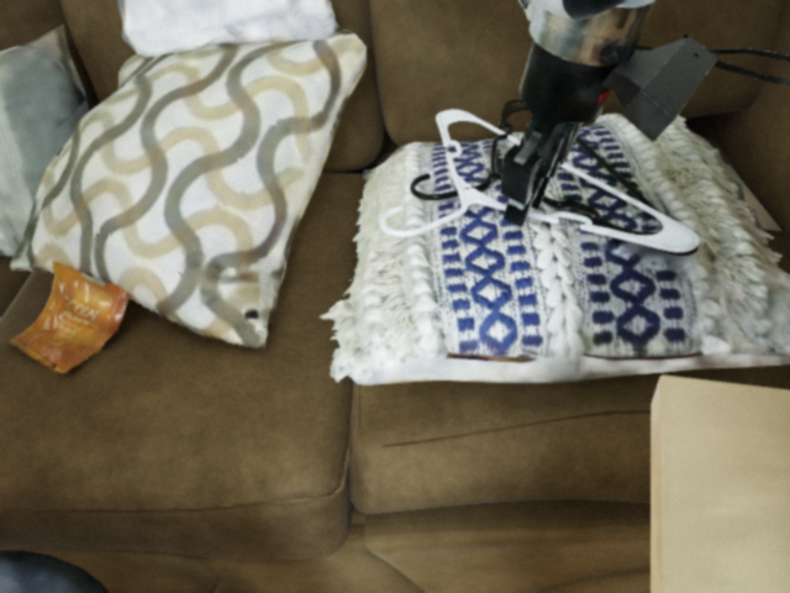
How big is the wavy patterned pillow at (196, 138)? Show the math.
True size ≈ 37.7 cm
Opposite edges: (138, 303), (231, 43)
Size in pixels = √((231 - 138)² + (303 - 43)²) = 276 px
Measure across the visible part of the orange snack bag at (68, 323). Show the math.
True size ≈ 12.3 cm
Opposite edges: (45, 365), (94, 279)
Size in pixels = √((94 - 45)² + (365 - 279)²) = 99 px
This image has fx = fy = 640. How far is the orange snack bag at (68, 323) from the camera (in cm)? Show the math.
Distance from the camera = focal length × true size / size in pixels = 640 × 12.3 / 99 = 79.5 cm
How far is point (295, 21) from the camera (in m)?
0.891
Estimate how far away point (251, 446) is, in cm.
68.3
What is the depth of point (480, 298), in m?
0.603
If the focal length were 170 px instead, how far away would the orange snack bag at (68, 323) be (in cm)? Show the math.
Distance from the camera = focal length × true size / size in pixels = 170 × 12.3 / 99 = 21.1 cm
